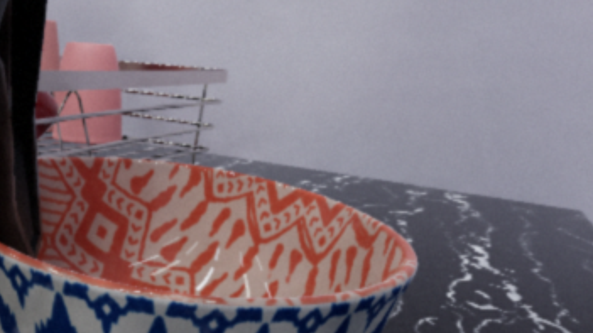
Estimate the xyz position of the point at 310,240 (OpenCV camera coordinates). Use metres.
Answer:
(0.004, 0.024, 0.188)

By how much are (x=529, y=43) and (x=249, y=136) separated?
341 mm

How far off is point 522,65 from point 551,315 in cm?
38.8

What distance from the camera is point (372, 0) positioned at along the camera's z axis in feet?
2.31

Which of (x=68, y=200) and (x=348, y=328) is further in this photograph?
(x=68, y=200)

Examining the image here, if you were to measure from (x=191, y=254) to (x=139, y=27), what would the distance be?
0.66 m

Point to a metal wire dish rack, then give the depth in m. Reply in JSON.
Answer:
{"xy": [54, 78], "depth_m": 0.355}

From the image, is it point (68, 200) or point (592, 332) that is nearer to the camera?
point (68, 200)

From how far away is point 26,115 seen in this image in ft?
0.49

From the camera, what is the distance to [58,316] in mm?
94

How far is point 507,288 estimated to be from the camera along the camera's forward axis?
15.52 inches

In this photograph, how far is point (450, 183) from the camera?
716 mm

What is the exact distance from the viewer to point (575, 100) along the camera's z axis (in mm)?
672

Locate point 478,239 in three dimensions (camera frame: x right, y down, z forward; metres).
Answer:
(0.147, 0.061, 0.502)

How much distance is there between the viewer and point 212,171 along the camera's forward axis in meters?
0.20

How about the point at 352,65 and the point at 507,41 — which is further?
the point at 352,65

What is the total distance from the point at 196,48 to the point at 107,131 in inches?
8.86

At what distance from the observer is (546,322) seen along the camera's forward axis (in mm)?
348
